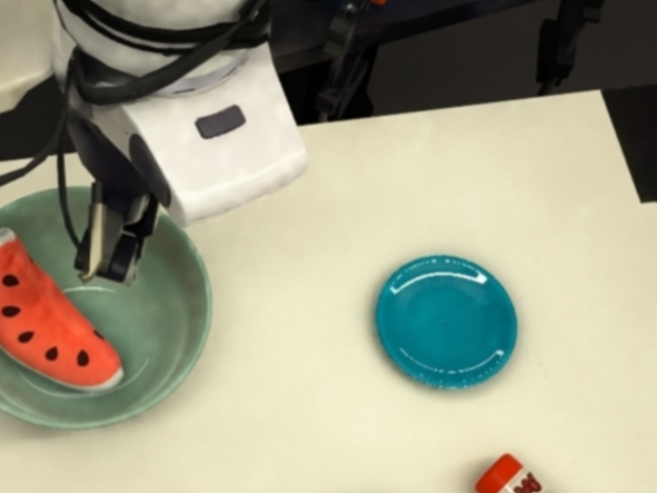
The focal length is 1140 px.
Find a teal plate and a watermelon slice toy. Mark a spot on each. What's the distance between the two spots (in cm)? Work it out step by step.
Teal plate: at (440, 327), depth ≈ 80.2 cm
Watermelon slice toy: at (39, 338), depth ≈ 72.6 cm
Offset across the image ≈ 27.1 cm
Depth offset = 80.2 - 72.6 = 7.6 cm
Straight-line distance = √(offset across the image² + depth offset²) = √(27.1² + 7.6²) = 28.1 cm
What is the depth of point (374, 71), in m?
1.86
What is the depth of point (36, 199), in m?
0.74
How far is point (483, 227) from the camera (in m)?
0.84
